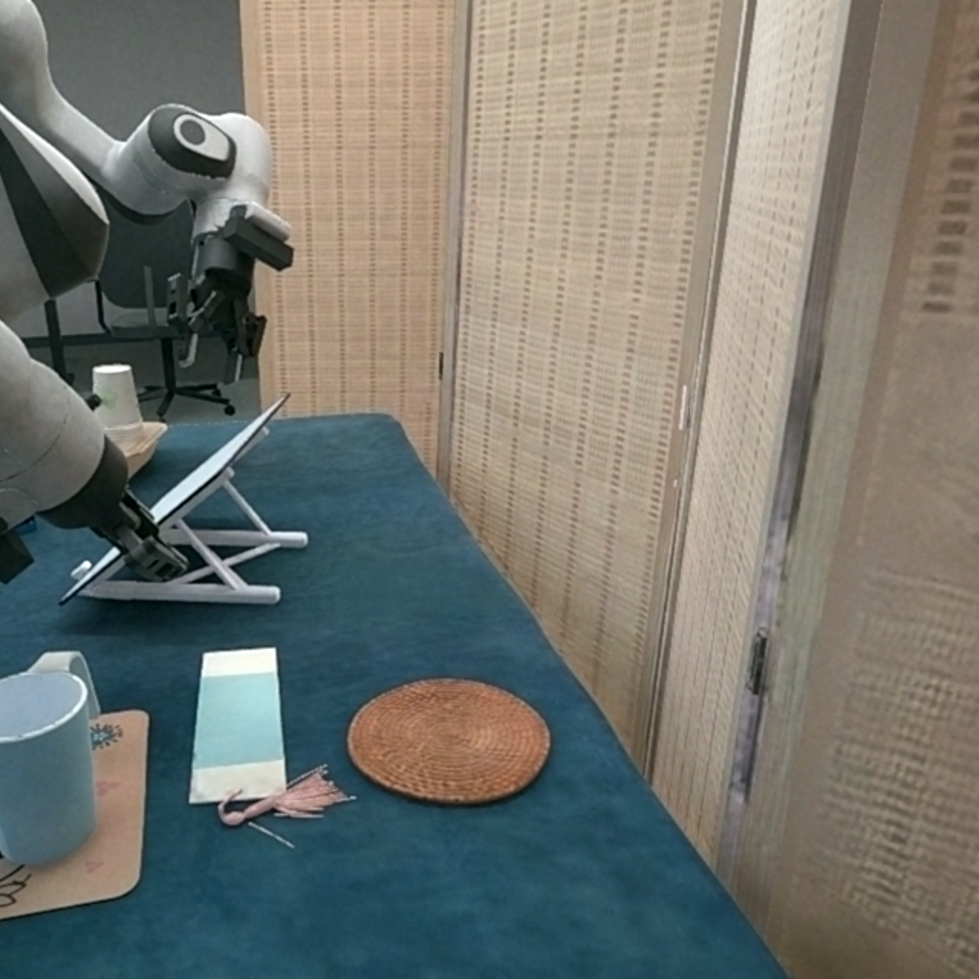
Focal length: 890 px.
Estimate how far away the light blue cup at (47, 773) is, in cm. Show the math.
Actual span: about 12.1 cm
Opposite edges: (14, 674), (73, 851)
Span in the image = sqrt((73 - 14)^2 + (851 - 674)^2) = 187 px
Distance from the camera = focal length * actual span / span in the image = 890 * 12.1 / 187 = 57.6 cm
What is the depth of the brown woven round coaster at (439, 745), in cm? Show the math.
Actual span: about 15.4 cm
Opposite edges: (347, 741), (550, 741)
Span in the image = 550 - 347 = 203 px
Distance from the camera = focal length * actual span / span in the image = 890 * 15.4 / 203 = 67.5 cm
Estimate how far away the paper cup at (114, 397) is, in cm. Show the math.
Actual span: about 9.5 cm
Opposite edges: (107, 365), (121, 426)
Span in the image = sqrt((121 - 107)^2 + (426 - 365)^2) = 63 px
Distance from the camera = focal length * actual span / span in the image = 890 * 9.5 / 63 = 134.2 cm
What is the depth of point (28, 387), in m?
0.531
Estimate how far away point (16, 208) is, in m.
0.530
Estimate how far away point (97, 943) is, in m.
0.516
